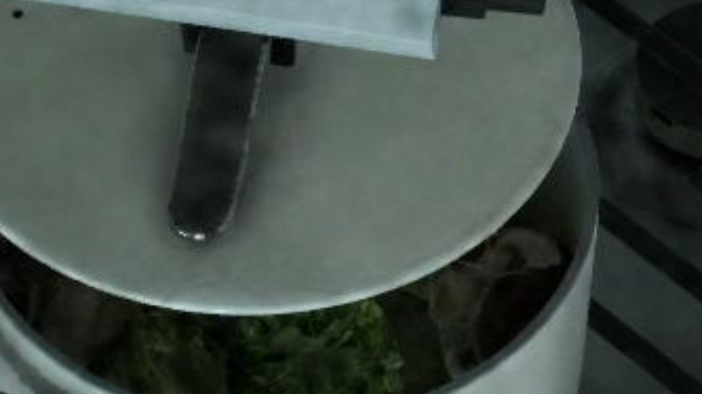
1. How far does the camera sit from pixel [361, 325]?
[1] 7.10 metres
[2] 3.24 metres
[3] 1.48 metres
3
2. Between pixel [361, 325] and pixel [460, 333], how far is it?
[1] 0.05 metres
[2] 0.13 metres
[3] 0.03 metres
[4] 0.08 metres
3
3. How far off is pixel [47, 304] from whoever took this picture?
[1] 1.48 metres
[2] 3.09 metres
1
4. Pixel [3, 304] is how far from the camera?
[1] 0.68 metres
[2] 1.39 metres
2
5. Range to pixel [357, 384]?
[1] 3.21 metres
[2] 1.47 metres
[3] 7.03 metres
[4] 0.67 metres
2
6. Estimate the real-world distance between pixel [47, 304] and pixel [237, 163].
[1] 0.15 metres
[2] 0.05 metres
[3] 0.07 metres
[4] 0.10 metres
1
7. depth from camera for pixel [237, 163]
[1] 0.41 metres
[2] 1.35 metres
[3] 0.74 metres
2
